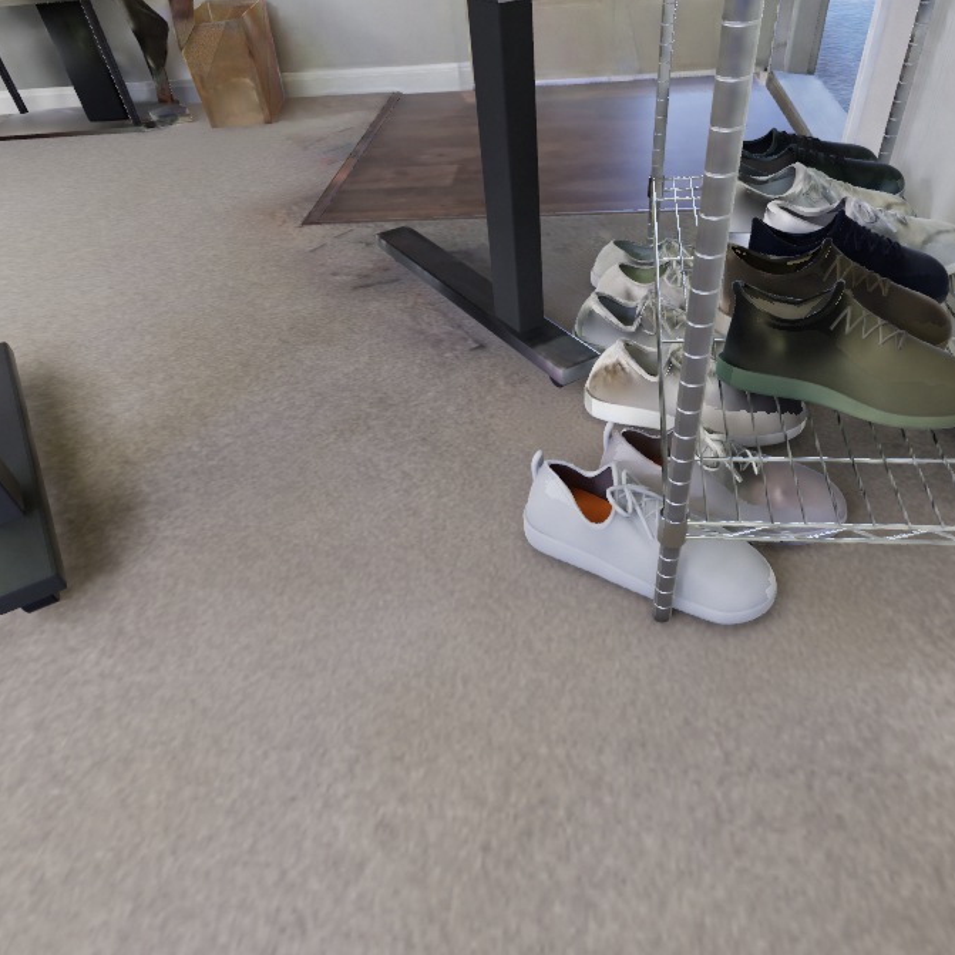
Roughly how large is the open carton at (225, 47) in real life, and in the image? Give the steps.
Real size ~ 41.8 cm
Opposite edges: (215, 0), (242, 125)
Size in pixels = sqrt((242 - 215)**2 + (125 - 0)**2) = 128 px
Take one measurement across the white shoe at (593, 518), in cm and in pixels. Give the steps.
Real size ~ 12.5 cm
Opposite edges: (585, 570), (603, 466)
Size in pixels = sqrt((603 - 585)**2 + (570 - 466)**2) = 106 px
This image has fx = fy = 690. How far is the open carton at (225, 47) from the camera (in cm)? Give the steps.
Depth = focal length * real size / size in pixels = 690 * 41.8 / 128 = 225.3 cm
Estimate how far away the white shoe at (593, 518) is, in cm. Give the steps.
Depth = focal length * real size / size in pixels = 690 * 12.5 / 106 = 81.4 cm
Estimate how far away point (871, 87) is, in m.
1.32
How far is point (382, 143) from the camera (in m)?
2.03
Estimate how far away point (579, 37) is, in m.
2.06
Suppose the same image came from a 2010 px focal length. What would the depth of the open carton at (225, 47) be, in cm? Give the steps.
Depth = focal length * real size / size in pixels = 2010 * 41.8 / 128 = 656.4 cm
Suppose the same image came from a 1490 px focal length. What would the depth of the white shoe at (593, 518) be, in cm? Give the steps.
Depth = focal length * real size / size in pixels = 1490 * 12.5 / 106 = 175.7 cm
